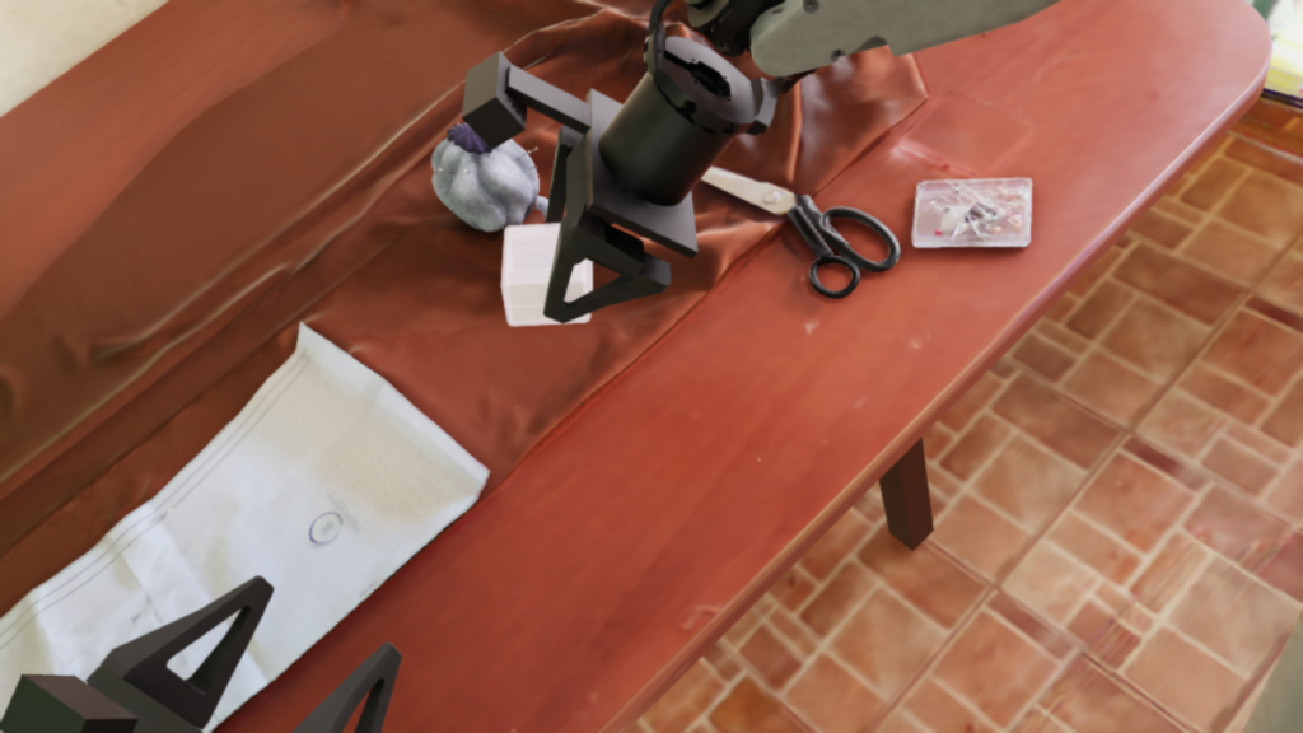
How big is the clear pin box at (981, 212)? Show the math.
Real size ≈ 7.7 cm
Edge pixels: (913, 212), (1030, 212)
Size in pixels = 1030 - 913 = 117 px
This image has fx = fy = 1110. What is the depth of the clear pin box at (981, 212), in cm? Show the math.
Depth = focal length * real size / size in pixels = 1110 * 7.7 / 117 = 73.1 cm
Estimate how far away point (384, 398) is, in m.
0.788
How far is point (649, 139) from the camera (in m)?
0.568
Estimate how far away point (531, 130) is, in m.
0.947
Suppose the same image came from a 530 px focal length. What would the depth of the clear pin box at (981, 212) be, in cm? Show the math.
Depth = focal length * real size / size in pixels = 530 * 7.7 / 117 = 34.9 cm
